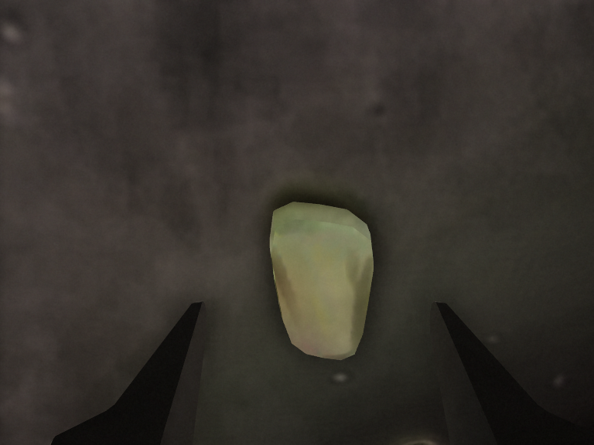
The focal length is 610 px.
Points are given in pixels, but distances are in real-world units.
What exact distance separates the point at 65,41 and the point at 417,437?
0.403ft

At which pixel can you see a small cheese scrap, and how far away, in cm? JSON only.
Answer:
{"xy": [321, 321], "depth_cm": 11.3}

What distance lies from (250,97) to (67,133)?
0.094ft

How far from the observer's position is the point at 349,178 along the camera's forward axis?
102 mm

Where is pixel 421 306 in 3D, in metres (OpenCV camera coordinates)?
(0.025, 0.017, 0.124)

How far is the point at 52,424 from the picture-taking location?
13.7 cm

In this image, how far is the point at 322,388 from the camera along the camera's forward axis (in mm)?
138

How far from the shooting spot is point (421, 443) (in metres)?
0.16

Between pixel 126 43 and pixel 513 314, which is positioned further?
pixel 513 314

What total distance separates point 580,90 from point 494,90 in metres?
0.01

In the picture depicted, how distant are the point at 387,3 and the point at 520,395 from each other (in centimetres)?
5.5

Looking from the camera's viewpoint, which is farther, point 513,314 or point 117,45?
point 513,314

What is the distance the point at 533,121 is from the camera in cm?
9.9

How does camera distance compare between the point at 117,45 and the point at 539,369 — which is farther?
the point at 539,369

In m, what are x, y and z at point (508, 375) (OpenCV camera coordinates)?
(0.028, 0.020, 0.080)

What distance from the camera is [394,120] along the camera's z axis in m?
0.10

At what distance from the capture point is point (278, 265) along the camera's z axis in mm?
104

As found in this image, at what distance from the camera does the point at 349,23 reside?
0.282 ft
